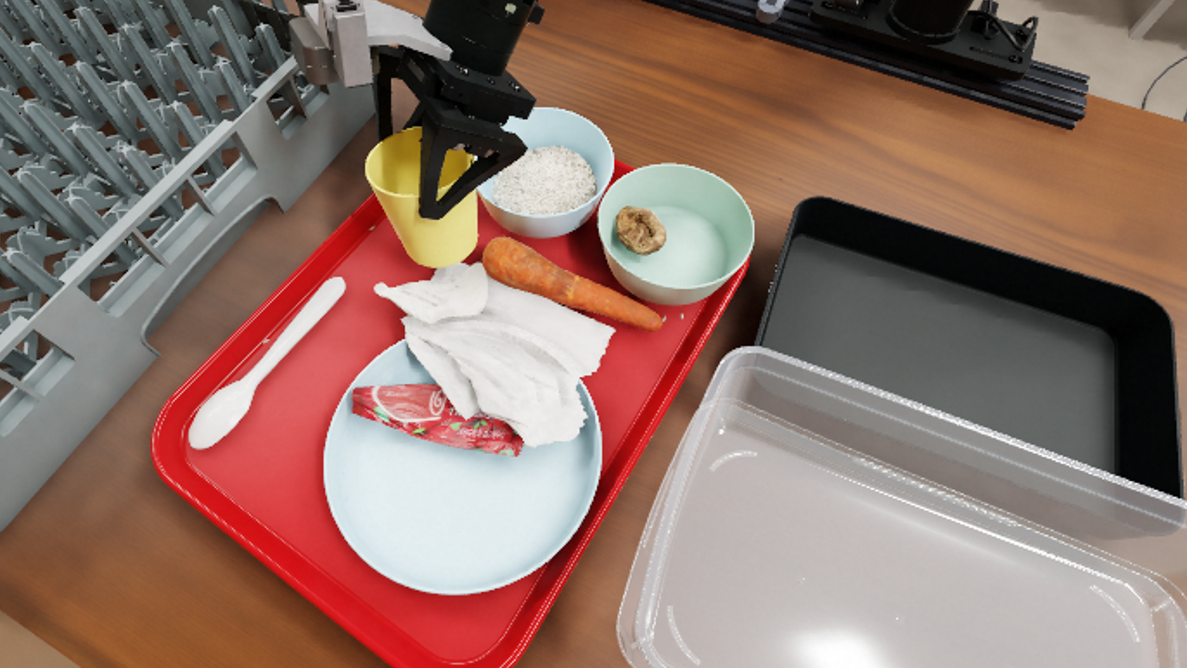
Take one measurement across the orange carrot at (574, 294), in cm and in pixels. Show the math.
Physical size ≈ 13.8 cm
Opposite edges: (484, 250), (645, 330)
Size in the image = √((645 - 484)² + (330 - 250)²) = 180 px
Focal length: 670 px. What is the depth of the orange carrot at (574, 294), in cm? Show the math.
Depth = focal length · physical size / size in the image = 670 · 13.8 / 180 = 51.4 cm
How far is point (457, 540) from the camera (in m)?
0.433
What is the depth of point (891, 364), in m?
0.502
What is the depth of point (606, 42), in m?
0.697
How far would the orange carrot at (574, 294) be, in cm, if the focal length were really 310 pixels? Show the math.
Depth = focal length · physical size / size in the image = 310 · 13.8 / 180 = 23.8 cm
